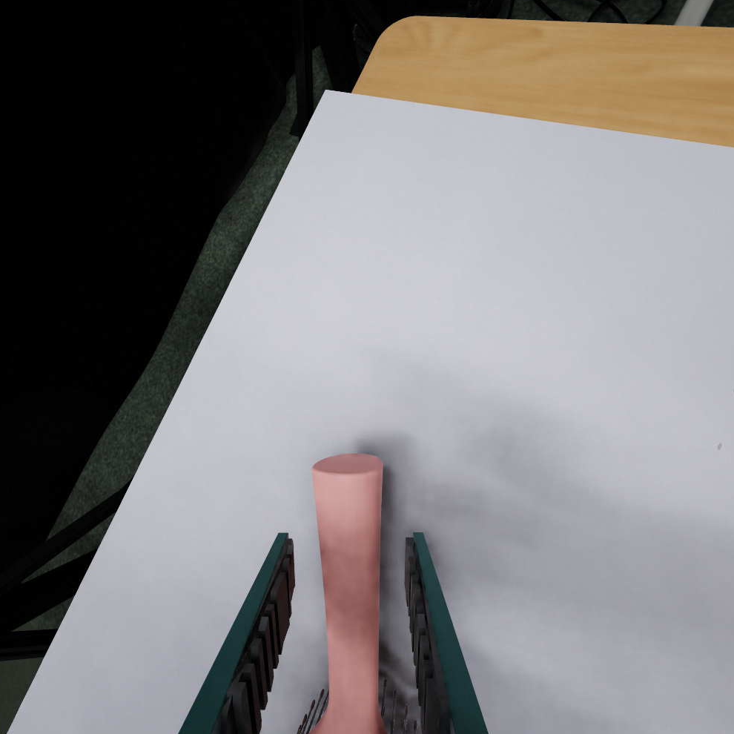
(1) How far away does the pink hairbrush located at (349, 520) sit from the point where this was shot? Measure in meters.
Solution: Depth: 0.094 m.
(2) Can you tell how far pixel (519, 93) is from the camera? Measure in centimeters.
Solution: That's 15.5 cm.
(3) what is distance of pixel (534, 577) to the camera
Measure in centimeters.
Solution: The depth is 10.9 cm.
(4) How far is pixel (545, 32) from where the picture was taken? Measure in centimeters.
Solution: Close to 15.5 cm.
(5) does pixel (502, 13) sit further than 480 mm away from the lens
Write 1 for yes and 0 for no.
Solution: 1
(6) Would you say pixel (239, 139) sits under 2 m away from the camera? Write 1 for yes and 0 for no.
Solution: 1
